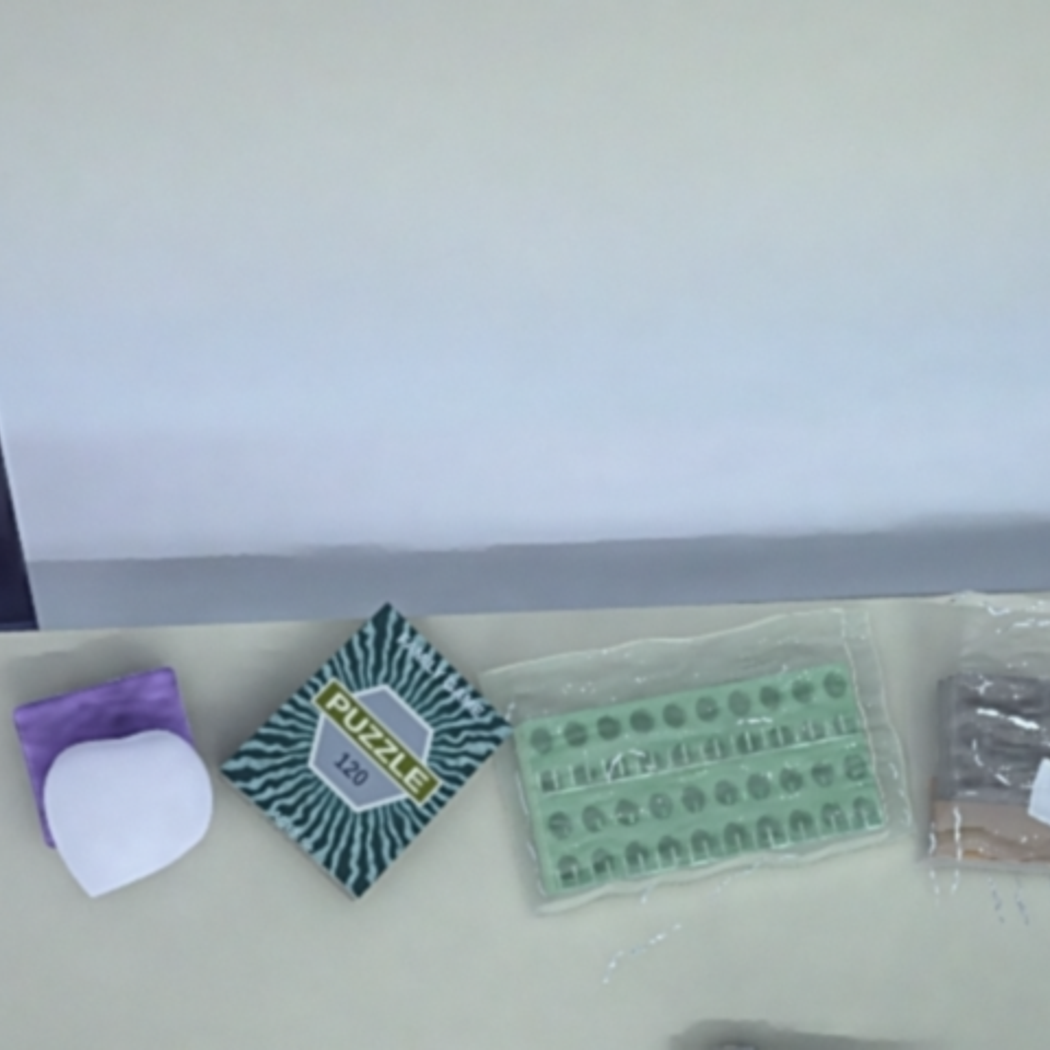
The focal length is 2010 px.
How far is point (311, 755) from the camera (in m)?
1.459
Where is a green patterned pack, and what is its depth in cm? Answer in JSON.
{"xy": [714, 784], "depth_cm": 150.6}
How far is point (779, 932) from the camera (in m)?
1.530
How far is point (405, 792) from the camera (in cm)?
146.4
